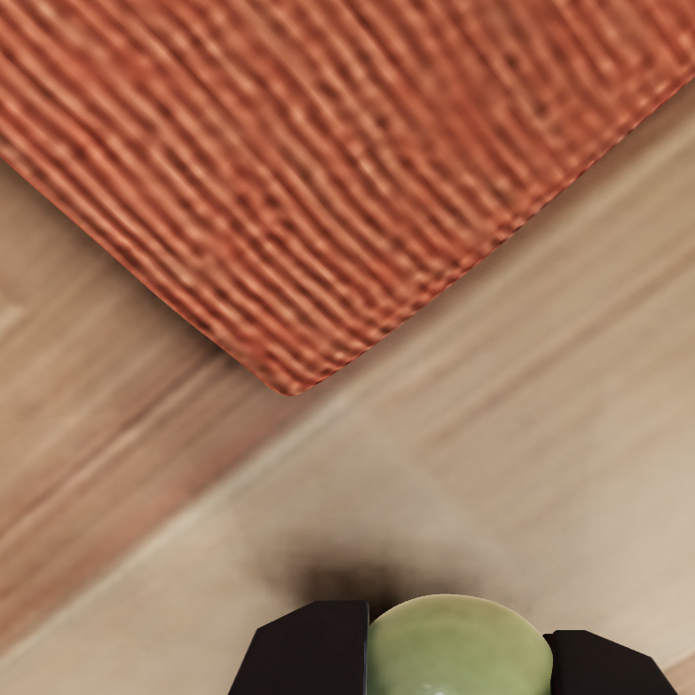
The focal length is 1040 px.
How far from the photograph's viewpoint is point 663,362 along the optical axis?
4.53 inches

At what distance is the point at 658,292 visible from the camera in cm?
11.1

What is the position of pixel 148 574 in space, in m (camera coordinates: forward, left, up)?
(0.131, 0.025, -0.029)

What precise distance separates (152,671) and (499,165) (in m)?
0.084

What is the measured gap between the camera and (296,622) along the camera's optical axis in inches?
4.37

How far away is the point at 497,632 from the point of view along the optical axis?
4.17 inches

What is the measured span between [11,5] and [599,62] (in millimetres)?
50

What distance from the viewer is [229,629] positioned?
13.4 centimetres

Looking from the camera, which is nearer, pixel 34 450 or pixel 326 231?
pixel 326 231

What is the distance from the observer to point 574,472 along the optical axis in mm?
122

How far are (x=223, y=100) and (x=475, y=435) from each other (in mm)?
49

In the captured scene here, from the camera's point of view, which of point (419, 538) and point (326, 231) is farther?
point (419, 538)

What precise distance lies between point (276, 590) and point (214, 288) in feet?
0.155

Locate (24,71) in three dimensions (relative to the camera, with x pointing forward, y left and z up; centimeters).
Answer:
(9.3, 2.8, 2.4)

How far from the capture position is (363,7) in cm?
9.0

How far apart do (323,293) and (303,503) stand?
0.034 meters

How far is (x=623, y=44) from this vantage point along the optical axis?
90 millimetres

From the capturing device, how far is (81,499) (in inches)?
4.98

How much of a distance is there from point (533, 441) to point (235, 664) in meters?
0.051

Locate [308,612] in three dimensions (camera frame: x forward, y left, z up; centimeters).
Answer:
(11.2, 0.4, -2.9)
